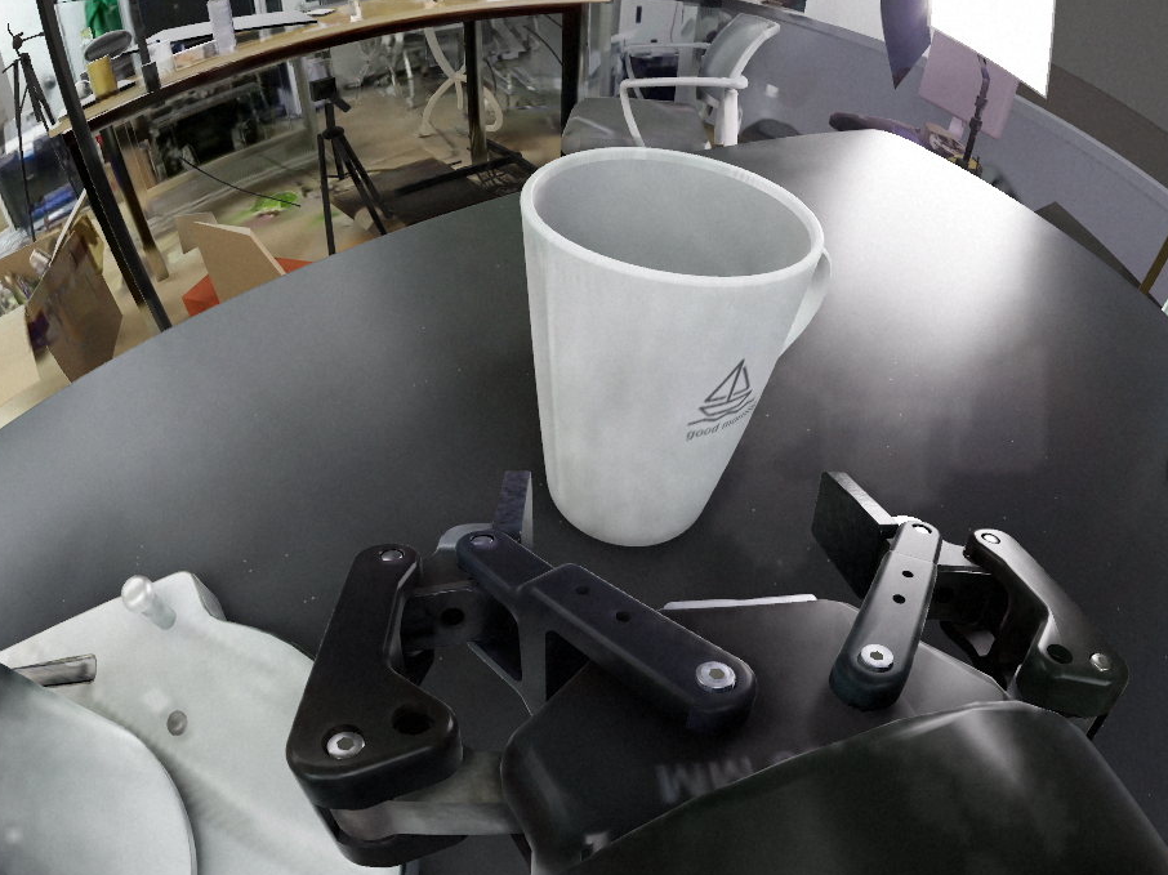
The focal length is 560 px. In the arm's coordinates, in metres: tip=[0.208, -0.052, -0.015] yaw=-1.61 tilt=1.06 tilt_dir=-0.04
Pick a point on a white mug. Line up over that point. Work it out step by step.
White mug: pixel (741, 259)
Where the gripper would land: (649, 564)
Gap right in the image ≈ 0.027 m
Gap up in the image ≈ 0.064 m
Image right, in the arm's axes = (cos(yaw), sin(yaw)) = (cos(-1.61), sin(-1.61)) = (-0.039, -0.999)
Image up, in the arm's axes = (-sin(yaw), cos(yaw)) = (0.999, -0.039)
Move = gap right × image right + gap up × image up = 0.027 × (-0.039, -0.999) + 0.064 × (0.999, -0.039) = (0.063, -0.029) m
Goal = tip + move = (0.208, -0.052) + (0.063, -0.029) = (0.271, -0.081) m
Length of the move = √(0.063² + (-0.029)²) = 0.069 m
Lined up before moving (within 0.02 m)? 0.069 ≥ 0.02, so no
